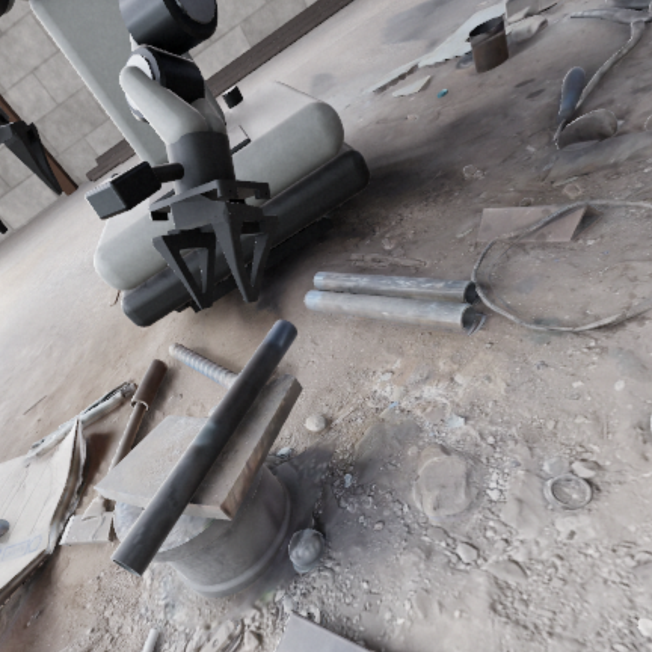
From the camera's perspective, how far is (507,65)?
1.03 m

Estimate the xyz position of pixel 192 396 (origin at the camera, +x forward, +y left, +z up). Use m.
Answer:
(0.710, 0.215, -0.117)

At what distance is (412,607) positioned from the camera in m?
0.33

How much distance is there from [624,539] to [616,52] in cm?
82.8

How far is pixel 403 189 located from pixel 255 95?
41.0 centimetres

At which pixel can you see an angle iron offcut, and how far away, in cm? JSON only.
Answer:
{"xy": [504, 224], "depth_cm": 64.0}

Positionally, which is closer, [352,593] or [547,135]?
[352,593]

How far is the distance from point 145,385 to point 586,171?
71.8 cm

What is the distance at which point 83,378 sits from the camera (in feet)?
3.14

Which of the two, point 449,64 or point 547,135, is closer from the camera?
point 547,135

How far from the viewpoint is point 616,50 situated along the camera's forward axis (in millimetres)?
850

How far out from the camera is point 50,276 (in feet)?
5.98

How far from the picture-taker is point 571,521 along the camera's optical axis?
0.35m

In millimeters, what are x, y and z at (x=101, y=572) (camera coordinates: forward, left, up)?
(513, 278, -307)

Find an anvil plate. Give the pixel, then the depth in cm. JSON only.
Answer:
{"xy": [212, 494], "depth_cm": 36.1}

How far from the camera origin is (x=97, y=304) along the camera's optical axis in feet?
4.20

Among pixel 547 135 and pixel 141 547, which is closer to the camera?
pixel 141 547

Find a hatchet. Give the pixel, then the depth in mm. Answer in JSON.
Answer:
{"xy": [97, 522], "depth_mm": 570}

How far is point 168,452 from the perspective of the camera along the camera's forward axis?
0.43m

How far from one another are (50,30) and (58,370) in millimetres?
677
